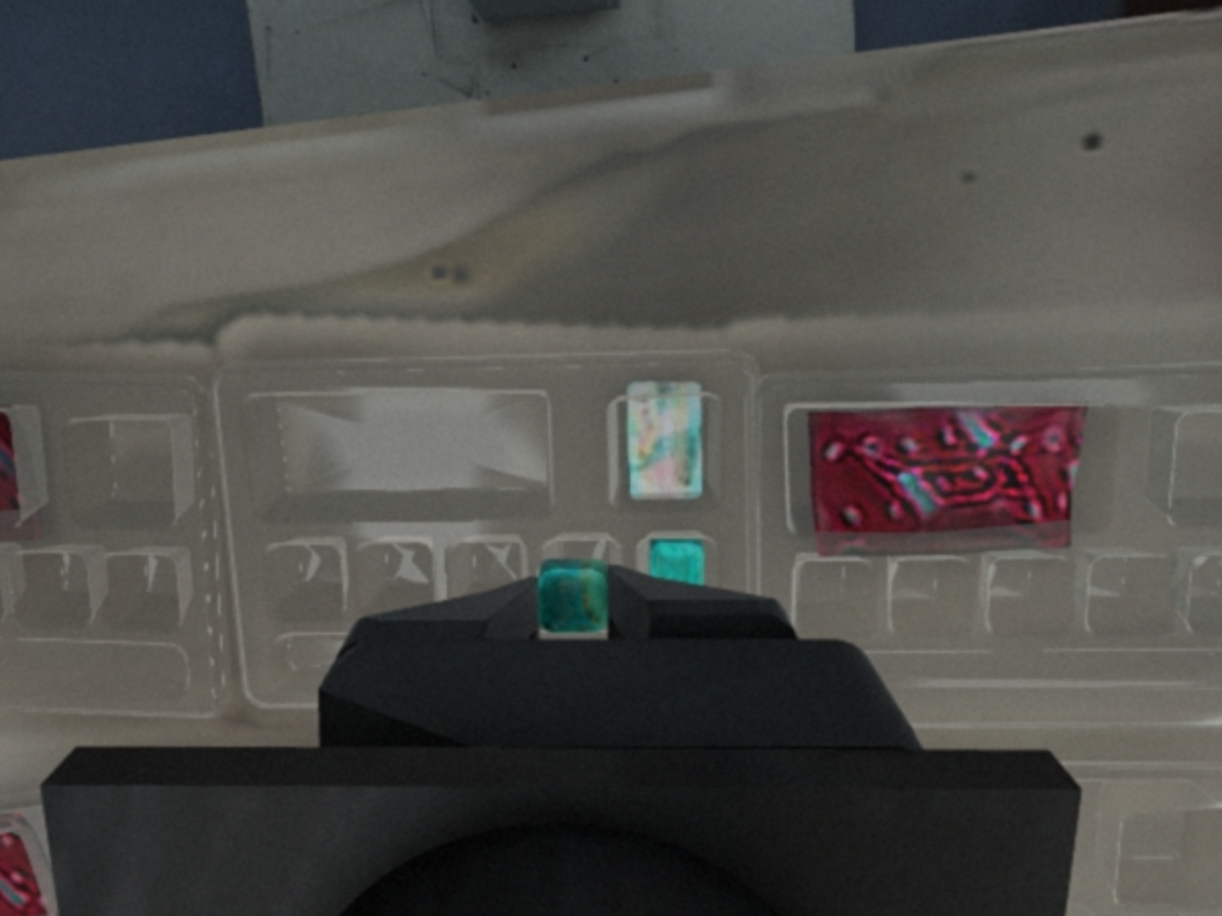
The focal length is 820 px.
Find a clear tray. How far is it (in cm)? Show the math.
Pixel: (113, 484)
Edges: (13, 711), (18, 371)
Apparent span = √((18 − 13)² + (711 − 371)²) = 340 px
True span ≈ 10.3 cm
Depth = focal length × true span ÷ apparent span = 820 × 10.3 ÷ 340 = 24.8 cm
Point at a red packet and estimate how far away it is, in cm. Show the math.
Pixel: (1021, 451)
Edges: (810, 469), (1076, 469)
Apparent span = 1076 − 810 = 266 px
True span ≈ 7.3 cm
Depth = focal length × true span ÷ apparent span = 820 × 7.3 ÷ 266 = 22.5 cm
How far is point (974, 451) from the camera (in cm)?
22.2
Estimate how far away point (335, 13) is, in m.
0.68
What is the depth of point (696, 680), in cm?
10.1
